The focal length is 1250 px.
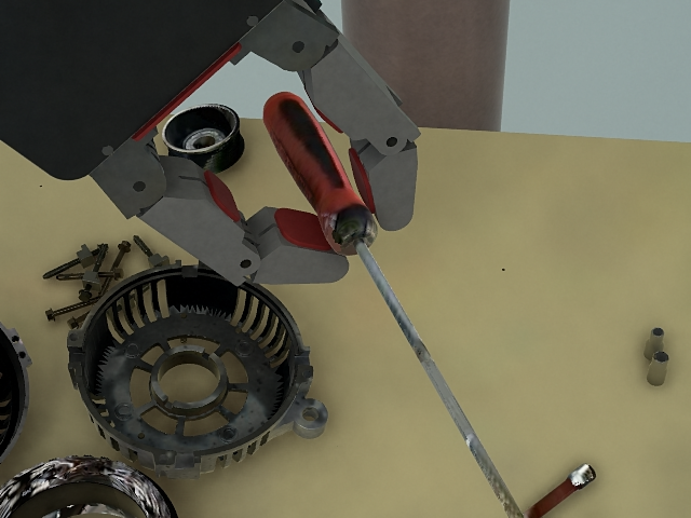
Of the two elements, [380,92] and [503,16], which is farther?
[503,16]

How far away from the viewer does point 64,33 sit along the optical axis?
52.8cm

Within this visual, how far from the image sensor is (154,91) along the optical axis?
0.56 m

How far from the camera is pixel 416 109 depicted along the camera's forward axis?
1.16 meters

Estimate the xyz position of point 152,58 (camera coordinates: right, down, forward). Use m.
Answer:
(-0.084, -0.088, 0.547)

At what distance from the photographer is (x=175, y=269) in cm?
82.4

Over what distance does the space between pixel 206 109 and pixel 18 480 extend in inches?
14.35

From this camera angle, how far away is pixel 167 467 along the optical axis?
74.0 centimetres

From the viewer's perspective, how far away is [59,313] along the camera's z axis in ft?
2.90

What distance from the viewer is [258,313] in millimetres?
832

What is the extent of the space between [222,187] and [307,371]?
0.19 m

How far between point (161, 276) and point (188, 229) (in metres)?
0.21

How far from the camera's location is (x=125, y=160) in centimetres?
57.9

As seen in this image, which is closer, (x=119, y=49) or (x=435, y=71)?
(x=119, y=49)

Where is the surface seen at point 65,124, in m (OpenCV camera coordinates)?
(-0.124, -0.060, 0.555)

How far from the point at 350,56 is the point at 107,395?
1.065 feet

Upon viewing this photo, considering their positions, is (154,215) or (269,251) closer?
(154,215)
